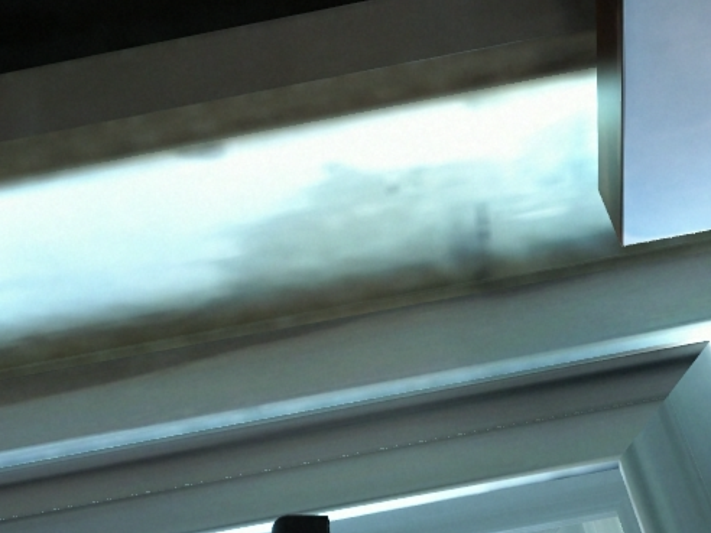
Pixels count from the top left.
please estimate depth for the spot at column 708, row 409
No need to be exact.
Around 33 centimetres
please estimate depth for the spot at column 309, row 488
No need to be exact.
Around 33 centimetres
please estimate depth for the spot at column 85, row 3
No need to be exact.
Around 45 centimetres
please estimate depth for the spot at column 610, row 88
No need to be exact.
Around 25 centimetres
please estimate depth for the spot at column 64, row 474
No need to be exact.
Around 34 centimetres
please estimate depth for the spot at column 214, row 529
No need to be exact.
Around 32 centimetres
